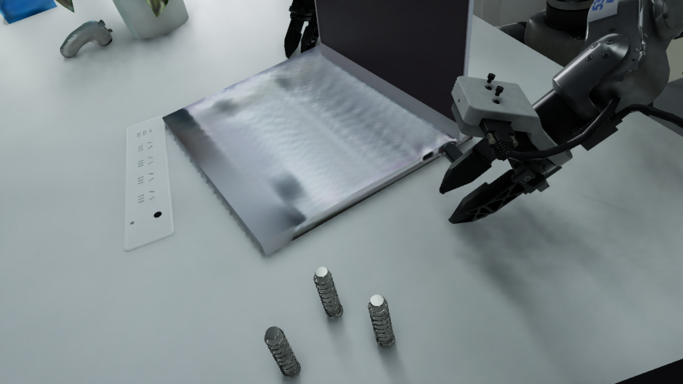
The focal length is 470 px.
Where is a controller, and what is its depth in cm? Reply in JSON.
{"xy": [101, 33], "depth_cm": 105.2}
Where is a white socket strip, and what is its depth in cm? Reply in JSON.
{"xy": [148, 157], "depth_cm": 68.3}
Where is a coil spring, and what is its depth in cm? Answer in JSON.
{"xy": [388, 313], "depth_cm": 37.1}
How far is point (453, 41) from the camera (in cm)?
50.2
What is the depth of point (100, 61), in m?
1.00
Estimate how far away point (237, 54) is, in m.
0.90
